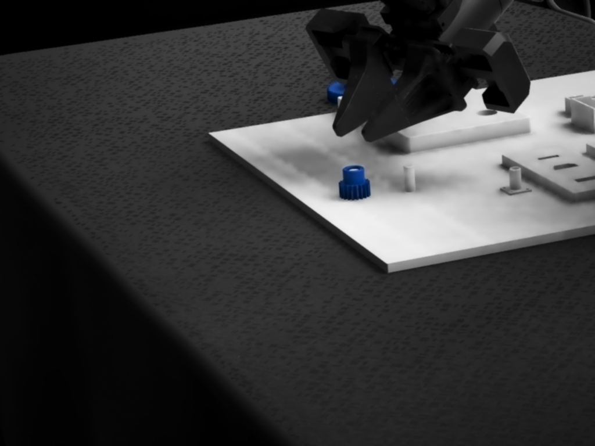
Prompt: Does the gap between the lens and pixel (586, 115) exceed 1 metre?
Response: Yes.

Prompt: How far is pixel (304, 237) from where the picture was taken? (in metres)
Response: 1.48

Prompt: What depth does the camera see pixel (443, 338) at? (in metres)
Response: 1.27

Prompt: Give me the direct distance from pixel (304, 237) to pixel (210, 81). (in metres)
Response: 0.48

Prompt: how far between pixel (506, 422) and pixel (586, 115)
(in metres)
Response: 0.56

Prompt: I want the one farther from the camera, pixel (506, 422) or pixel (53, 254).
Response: pixel (53, 254)

